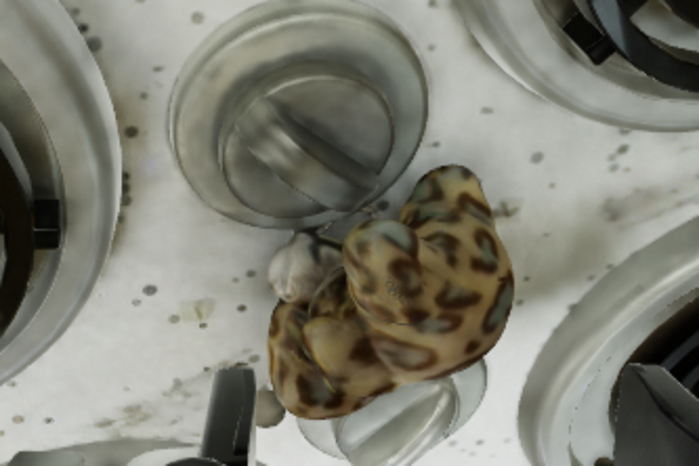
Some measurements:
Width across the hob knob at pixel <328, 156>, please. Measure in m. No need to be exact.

0.04 meters

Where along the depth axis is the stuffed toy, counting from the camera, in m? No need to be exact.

0.16 meters

